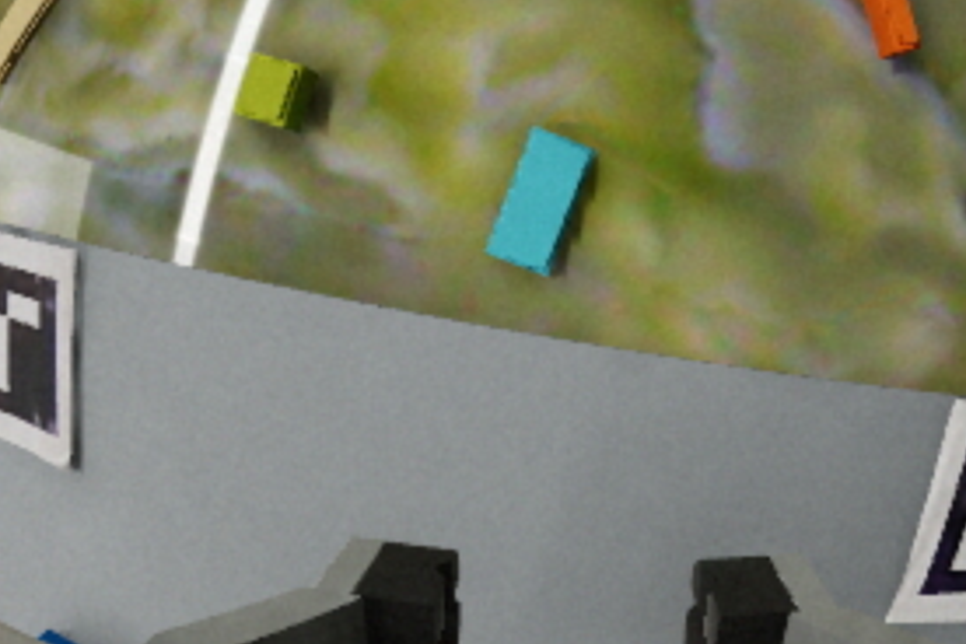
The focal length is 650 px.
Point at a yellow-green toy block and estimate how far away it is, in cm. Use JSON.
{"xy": [264, 85], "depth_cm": 14.3}
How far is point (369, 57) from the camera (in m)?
0.154
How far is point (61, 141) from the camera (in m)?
0.157
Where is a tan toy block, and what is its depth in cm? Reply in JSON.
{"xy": [15, 22], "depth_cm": 15.0}
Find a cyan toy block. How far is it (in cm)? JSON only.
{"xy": [544, 166], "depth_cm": 14.9}
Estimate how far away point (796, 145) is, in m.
0.153
